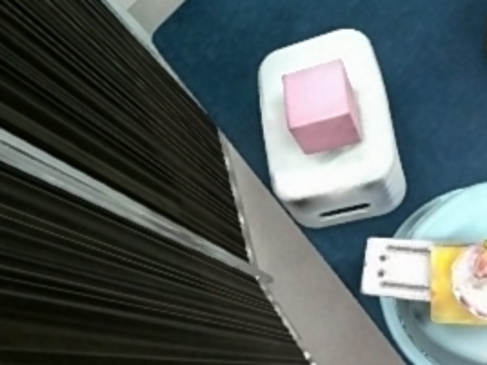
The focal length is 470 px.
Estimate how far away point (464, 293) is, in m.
0.409
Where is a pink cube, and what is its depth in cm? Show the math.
Position in the image: (324, 97)
Edges: (310, 67), (329, 148)
Apparent size = √((329 − 310)² + (148 − 67)²) = 83 px
True size ≈ 9.4 cm
Distance from the camera = focal length × true size ÷ apparent size = 470 × 9.4 ÷ 83 = 53.2 cm
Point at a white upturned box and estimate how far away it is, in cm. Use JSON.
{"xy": [338, 169], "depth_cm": 55.6}
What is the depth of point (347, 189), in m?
0.551
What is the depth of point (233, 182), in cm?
141.9
